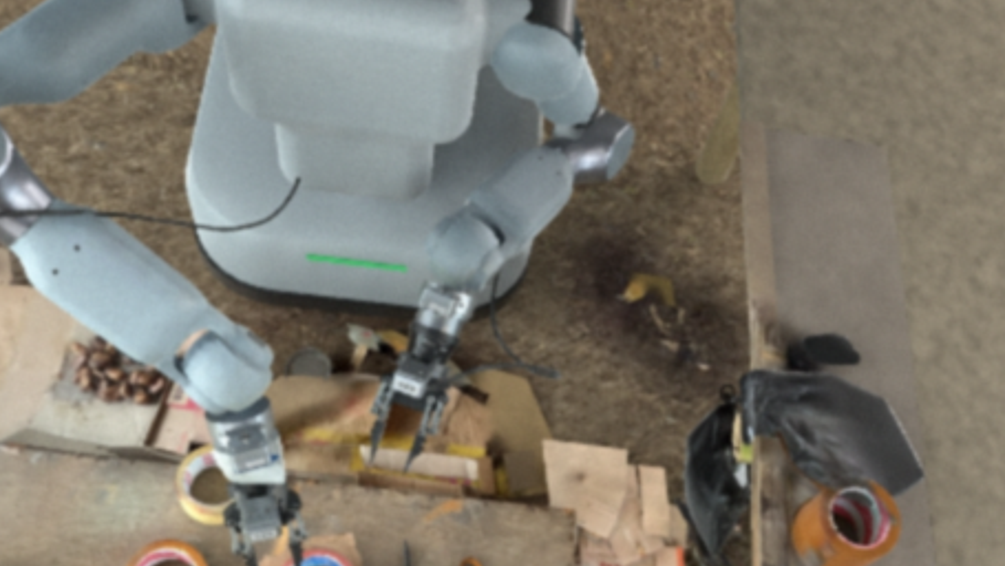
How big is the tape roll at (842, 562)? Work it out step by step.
Actual size ≈ 12.7 cm
Edge pixels: (804, 559), (889, 495)
Apparent size = √((889 - 804)² + (559 - 495)²) = 106 px
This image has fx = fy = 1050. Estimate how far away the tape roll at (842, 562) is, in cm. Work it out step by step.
Distance from the camera = focal length × actual size / apparent size = 1050 × 12.7 / 106 = 125.8 cm
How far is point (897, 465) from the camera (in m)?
1.301
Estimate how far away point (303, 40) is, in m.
1.187
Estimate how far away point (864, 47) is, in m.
1.666
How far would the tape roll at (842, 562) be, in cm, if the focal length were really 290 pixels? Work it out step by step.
Distance from the camera = focal length × actual size / apparent size = 290 × 12.7 / 106 = 34.7 cm
